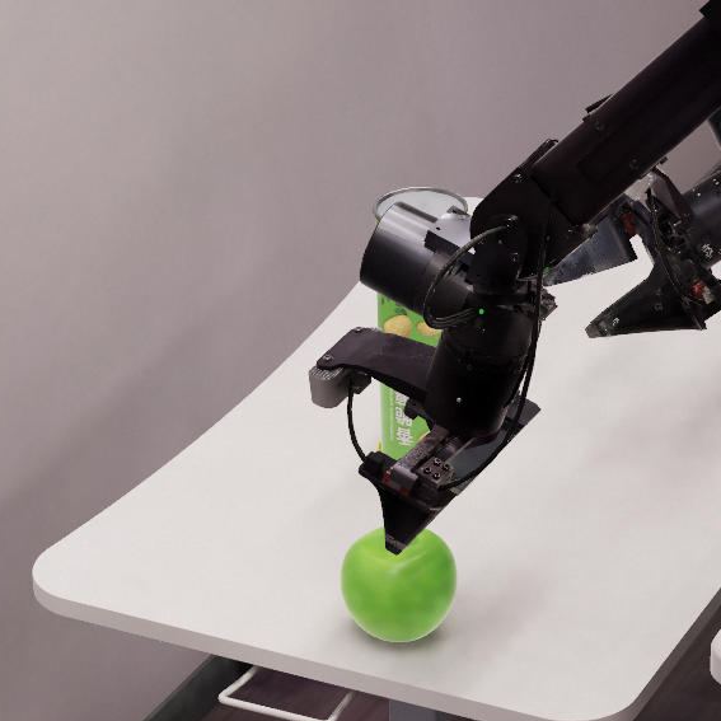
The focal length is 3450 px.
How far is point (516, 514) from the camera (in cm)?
252.4
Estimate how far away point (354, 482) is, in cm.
258.1
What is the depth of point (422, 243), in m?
2.219
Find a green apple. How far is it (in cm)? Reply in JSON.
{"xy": [421, 595], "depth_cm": 234.5}
